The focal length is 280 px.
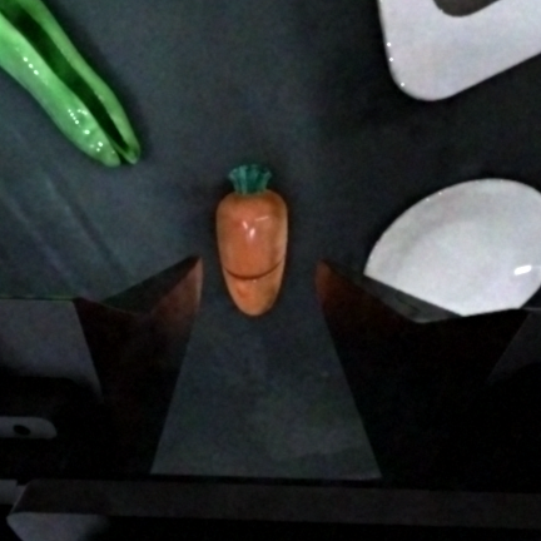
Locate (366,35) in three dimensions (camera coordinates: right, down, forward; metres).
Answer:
(0.037, -0.098, 0.128)

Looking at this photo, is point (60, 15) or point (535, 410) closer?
point (535, 410)

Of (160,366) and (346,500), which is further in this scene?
(160,366)

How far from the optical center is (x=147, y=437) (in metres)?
0.06

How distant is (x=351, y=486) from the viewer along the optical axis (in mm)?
42

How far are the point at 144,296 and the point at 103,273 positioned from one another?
12.3 cm

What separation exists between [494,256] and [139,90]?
20.7 cm

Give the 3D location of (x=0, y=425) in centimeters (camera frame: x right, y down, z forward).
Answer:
(-3.9, 2.2, 3.4)

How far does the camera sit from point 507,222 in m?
0.17

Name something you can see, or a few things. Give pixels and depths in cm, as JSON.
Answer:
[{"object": "orange toy vegetable", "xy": [241, 222], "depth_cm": 12.2}]

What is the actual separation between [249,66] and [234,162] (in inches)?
1.56

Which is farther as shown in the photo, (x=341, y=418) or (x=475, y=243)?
(x=341, y=418)

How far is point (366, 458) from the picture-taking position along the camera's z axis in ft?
0.89

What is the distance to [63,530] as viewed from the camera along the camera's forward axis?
0.084 feet

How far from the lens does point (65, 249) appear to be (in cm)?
15.3

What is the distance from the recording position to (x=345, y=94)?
13.7 cm

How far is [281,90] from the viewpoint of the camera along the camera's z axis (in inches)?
5.22
